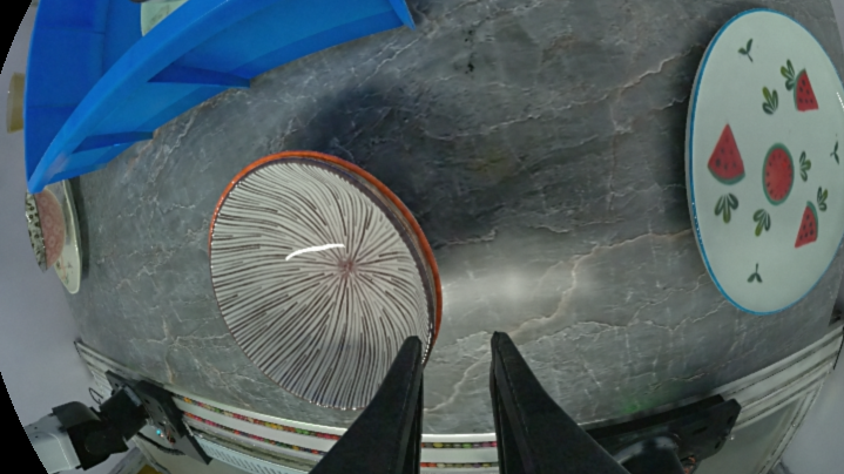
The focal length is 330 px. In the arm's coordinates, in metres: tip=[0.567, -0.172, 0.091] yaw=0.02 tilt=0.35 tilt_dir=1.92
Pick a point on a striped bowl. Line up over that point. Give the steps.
Striped bowl: pixel (329, 329)
Going straight down, the gripper lands at: (467, 264)
Error right in the image ≈ -0.074 m
Error up in the image ≈ -0.029 m
Image right, in the arm's axes = (cos(yaw), sin(yaw)) = (cos(0.02), sin(0.02)) = (1.000, 0.020)
Image up, in the arm's axes = (-sin(yaw), cos(yaw)) = (-0.020, 1.000)
Move = error right * image right + error up * image up = -0.074 * (1.000, 0.020) + (-0.029) * (-0.020, 1.000) = (-0.073, -0.030) m
New position = tip + move = (0.567, -0.172) + (-0.073, -0.030) = (0.494, -0.202) m
Length of the move = sqrt((-0.073)^2 + (-0.030)^2) = 0.079 m
Lined up already (within 0.02 m)? 0.079 >= 0.02, so no
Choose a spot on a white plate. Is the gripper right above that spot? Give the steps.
White plate: pixel (796, 193)
Going straight down, the gripper lands at: (467, 264)
Error right in the image ≈ 0.238 m
Error up in the image ≈ 0.046 m
Image right, in the arm's axes = (cos(yaw), sin(yaw)) = (cos(0.02), sin(0.02)) = (1.000, 0.020)
Image up, in the arm's axes = (-sin(yaw), cos(yaw)) = (-0.020, 1.000)
Move = error right * image right + error up * image up = 0.238 * (1.000, 0.020) + 0.046 * (-0.020, 1.000) = (0.237, 0.051) m
New position = tip + move = (0.567, -0.172) + (0.237, 0.051) = (0.804, -0.121) m
Length of the move = sqrt(0.237^2 + 0.051^2) = 0.242 m
Lined up (within 0.02 m)? 0.242 >= 0.02, so no
